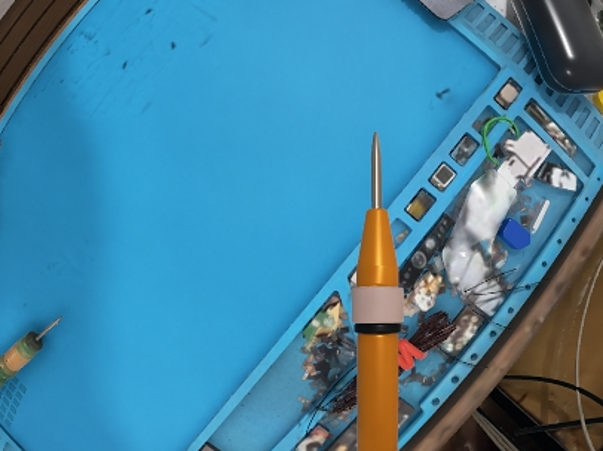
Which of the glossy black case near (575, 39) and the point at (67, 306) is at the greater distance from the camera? The point at (67, 306), it's more distant.
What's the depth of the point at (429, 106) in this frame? It's about 19.0 cm away.
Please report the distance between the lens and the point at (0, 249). That's 20.2 cm.
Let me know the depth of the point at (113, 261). Its depth is about 19.8 cm.
